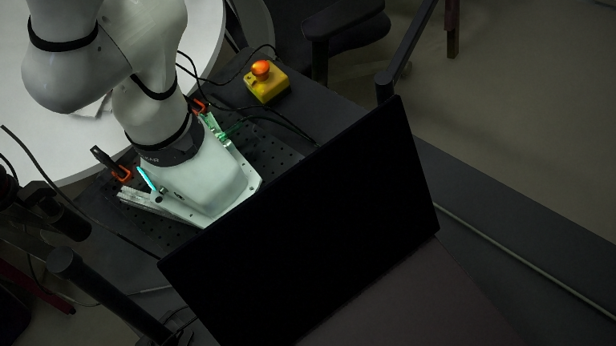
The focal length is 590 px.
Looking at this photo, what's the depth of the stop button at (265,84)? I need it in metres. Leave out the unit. 1.21
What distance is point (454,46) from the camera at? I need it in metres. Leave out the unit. 2.19
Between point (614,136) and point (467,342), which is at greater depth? point (614,136)
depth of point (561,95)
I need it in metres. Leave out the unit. 2.08
